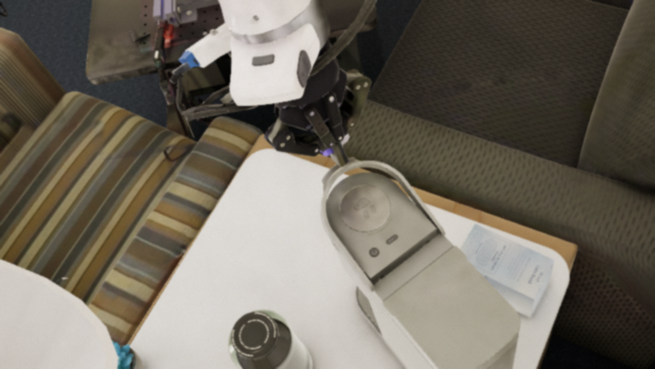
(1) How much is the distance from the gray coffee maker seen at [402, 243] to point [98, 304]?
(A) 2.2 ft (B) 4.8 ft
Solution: A
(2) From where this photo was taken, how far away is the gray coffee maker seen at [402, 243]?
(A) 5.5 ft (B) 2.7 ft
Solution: B
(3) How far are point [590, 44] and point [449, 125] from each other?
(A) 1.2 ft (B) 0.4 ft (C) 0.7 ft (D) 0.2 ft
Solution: A
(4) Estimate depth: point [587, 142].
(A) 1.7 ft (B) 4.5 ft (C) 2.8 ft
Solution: B
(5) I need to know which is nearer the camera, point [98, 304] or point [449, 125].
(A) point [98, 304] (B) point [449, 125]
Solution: A
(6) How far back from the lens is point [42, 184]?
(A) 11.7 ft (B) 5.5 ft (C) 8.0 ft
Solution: B
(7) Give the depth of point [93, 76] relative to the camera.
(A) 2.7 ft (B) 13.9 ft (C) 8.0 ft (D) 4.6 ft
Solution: D
